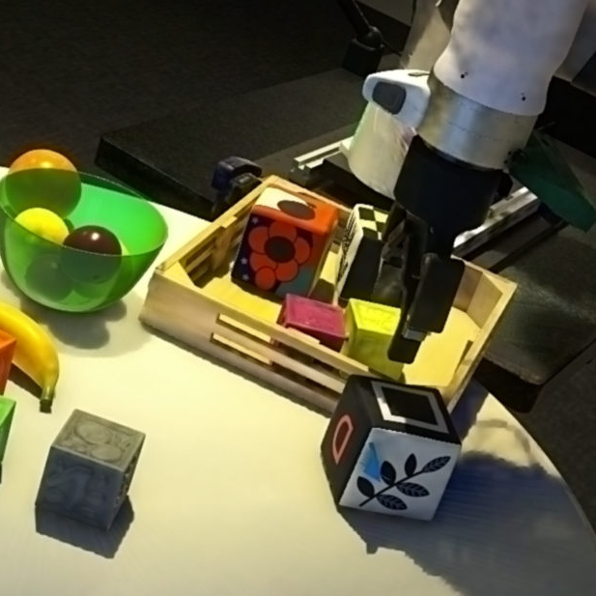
the gray cube at [89, 469] to the green bowl at [26, 262] straight line - 26 cm
camera range to the gray cube at [89, 469] - 97 cm
estimated 3D distance, point [314, 85] to point [565, 552] - 105 cm
measured distance point [310, 288] to point [430, 455] - 31 cm
Euclidean point [206, 402]–point [210, 325] - 8 cm
the green bowl at [26, 262] depth estimate - 118 cm
distance camera to point [310, 288] - 136 cm
